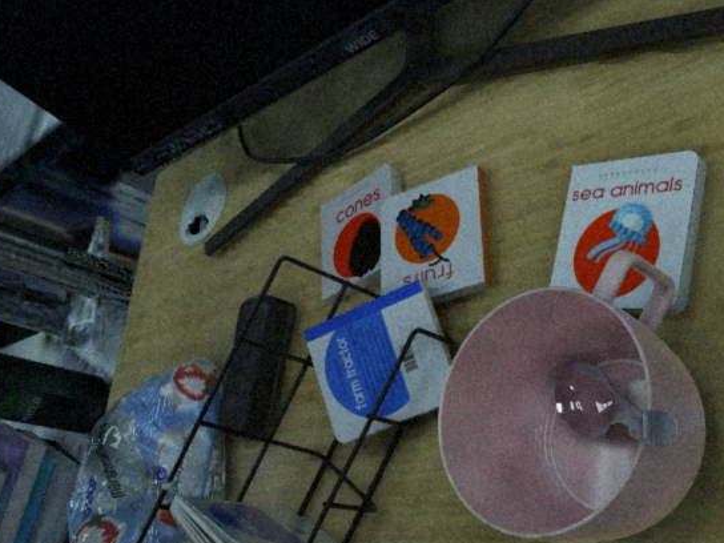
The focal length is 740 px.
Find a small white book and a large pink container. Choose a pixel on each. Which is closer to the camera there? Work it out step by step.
Small white book: at (434, 225), depth: about 56.7 cm
Large pink container: at (490, 447), depth: about 43.2 cm
Compare the depths: 43.2 < 56.7
Closer: large pink container
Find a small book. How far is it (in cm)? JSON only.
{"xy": [229, 541], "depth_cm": 48.2}
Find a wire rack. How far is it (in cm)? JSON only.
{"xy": [371, 509], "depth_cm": 52.9}
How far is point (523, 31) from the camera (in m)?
0.60
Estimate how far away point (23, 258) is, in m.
0.90
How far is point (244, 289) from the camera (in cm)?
75.5
